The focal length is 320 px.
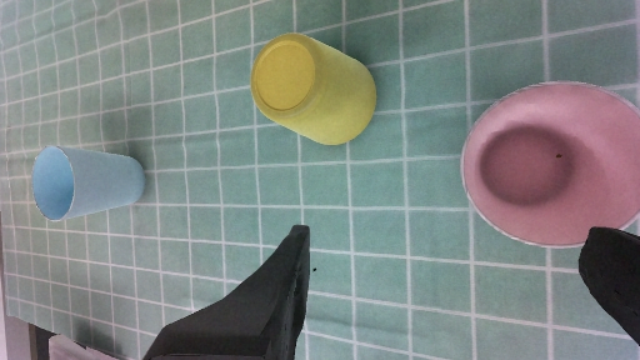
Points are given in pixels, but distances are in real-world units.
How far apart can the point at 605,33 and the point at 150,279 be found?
47.2 centimetres

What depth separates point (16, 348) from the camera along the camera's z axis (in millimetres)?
555

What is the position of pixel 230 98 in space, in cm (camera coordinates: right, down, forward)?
(-9.0, -8.2, 32.5)

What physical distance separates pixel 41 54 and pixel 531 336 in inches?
26.05

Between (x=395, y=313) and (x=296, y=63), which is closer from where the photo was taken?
(x=296, y=63)

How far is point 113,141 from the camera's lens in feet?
1.324

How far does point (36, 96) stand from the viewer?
473 mm

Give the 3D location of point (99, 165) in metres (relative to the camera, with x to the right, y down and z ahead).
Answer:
(-0.225, -0.015, 0.328)

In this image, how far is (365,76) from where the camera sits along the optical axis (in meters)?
0.248

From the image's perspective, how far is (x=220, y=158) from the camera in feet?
1.092

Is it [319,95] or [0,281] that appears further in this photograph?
[0,281]

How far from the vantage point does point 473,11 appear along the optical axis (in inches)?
9.14

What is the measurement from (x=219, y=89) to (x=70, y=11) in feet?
0.917

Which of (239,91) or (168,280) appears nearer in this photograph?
(239,91)

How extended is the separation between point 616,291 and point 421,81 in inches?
7.20

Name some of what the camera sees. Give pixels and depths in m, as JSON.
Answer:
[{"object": "yellow cup", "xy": [294, 61], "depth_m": 0.201}, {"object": "blue cup", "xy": [89, 178], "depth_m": 0.314}]

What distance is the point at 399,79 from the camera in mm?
255

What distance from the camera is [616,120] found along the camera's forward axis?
14.8cm
